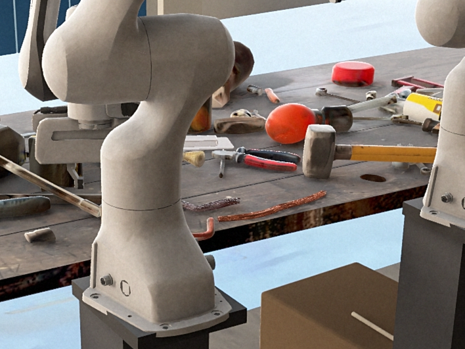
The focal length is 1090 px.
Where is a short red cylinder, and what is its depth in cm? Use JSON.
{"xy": [350, 79], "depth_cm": 257.1}
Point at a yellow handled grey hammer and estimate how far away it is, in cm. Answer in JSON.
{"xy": [323, 146], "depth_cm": 197.2}
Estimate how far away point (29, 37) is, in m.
1.582
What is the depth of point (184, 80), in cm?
140.1
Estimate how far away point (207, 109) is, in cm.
226.4
